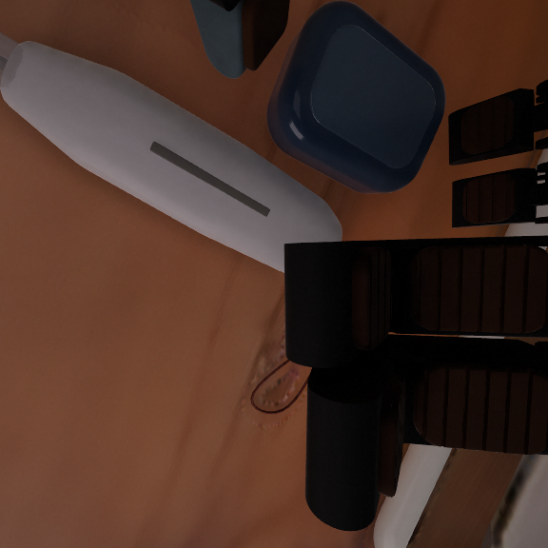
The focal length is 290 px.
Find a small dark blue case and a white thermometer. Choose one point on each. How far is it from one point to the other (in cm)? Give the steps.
Small dark blue case: at (356, 105), depth ≈ 9.6 cm
White thermometer: at (127, 134), depth ≈ 8.7 cm
Offset in the image plane ≈ 7.4 cm
Depth offset = 9.6 - 8.7 = 0.9 cm
Straight-line distance = √(offset in the image plane² + depth offset²) = √(7.4² + 0.9²) = 7.5 cm
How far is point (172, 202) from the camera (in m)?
0.097
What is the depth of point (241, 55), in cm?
7.6
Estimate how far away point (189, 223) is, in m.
0.102
